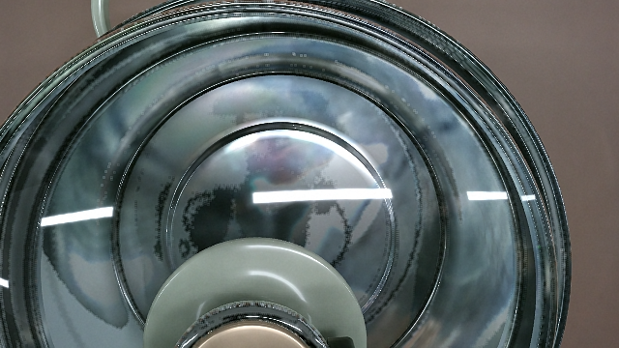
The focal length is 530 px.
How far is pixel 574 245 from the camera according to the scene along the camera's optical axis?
1.190ft

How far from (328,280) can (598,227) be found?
27.8 cm

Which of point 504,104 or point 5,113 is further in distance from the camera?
point 5,113

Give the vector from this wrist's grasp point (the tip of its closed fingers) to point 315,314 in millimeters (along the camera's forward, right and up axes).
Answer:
(4, 18, 18)

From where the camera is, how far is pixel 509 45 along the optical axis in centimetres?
34.5

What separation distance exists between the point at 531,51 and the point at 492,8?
0.039m

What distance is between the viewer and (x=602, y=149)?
356mm

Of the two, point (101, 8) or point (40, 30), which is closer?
point (101, 8)

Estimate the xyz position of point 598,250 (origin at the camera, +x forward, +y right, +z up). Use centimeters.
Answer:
(36.4, 20.0, -5.3)

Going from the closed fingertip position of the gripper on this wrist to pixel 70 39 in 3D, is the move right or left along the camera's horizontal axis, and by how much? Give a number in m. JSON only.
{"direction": "left", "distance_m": 0.135}

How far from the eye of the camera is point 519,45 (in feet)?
1.133

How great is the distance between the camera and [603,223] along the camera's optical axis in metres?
0.362

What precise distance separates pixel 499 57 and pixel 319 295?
0.815ft

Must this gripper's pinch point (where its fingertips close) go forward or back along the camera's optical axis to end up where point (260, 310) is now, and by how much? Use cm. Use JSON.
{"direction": "back", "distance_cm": 2.0}

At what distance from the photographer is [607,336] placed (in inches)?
14.63

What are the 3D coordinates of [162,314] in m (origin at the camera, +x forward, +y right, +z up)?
(0.161, -0.045, -0.043)

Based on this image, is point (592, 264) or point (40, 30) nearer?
point (40, 30)

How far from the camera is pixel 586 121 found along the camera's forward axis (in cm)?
35.3

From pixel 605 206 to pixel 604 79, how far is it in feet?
0.283

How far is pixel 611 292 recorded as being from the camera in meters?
0.368

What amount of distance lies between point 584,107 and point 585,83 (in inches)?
0.63

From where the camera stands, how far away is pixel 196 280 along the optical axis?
160 mm

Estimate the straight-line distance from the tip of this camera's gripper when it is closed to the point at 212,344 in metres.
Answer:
0.029

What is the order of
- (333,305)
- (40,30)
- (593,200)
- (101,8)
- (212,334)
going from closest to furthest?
(212,334)
(333,305)
(101,8)
(40,30)
(593,200)

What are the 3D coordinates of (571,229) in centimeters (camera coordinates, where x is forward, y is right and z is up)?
(36.1, 18.0, -3.8)

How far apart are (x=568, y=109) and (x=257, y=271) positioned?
0.279 meters

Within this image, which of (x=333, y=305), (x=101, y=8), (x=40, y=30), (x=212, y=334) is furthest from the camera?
(x=40, y=30)
